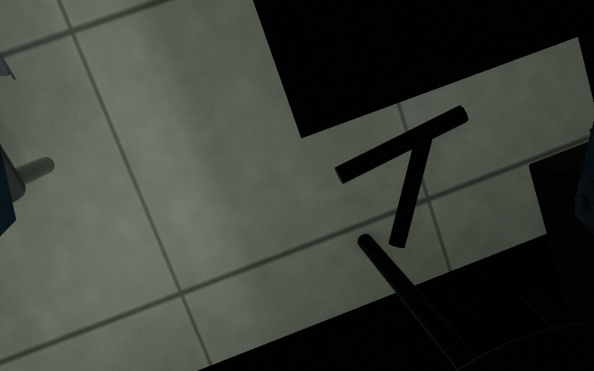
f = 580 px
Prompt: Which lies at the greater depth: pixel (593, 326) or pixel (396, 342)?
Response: pixel (396, 342)

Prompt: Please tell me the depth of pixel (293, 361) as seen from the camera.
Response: approximately 90.4cm

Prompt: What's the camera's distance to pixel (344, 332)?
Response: approximately 90.8cm

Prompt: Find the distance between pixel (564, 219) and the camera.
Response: approximately 85.3cm

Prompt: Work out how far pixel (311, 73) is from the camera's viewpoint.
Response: approximately 83.6cm

